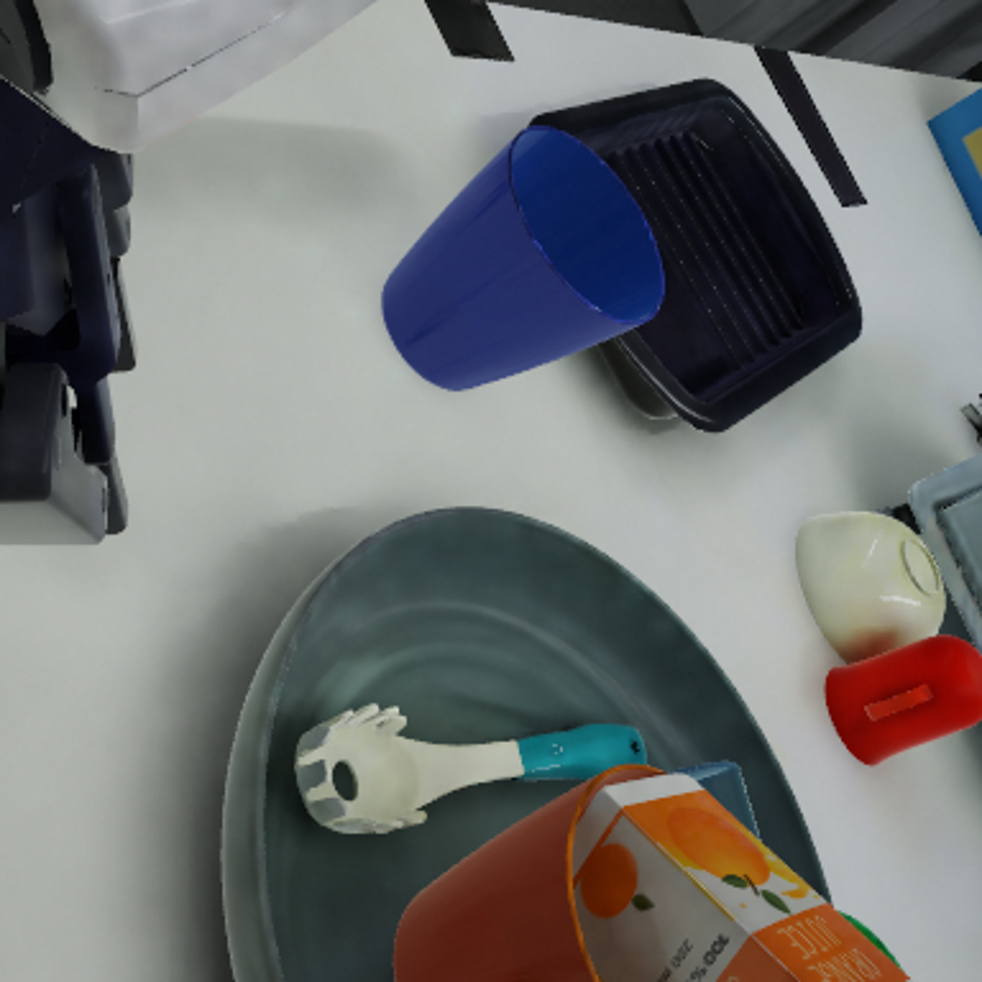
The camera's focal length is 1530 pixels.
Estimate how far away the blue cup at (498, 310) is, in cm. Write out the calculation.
True size ≈ 9.9 cm
Edge pixels: (429, 380), (623, 186)
Size in pixels = sqrt((623 - 429)^2 + (380 - 186)^2) = 274 px
Distance = focal length * true size / size in pixels = 1530 * 9.9 / 274 = 55.3 cm
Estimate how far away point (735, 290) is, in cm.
75.9
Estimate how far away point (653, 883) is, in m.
0.366
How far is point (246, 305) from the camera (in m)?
0.510
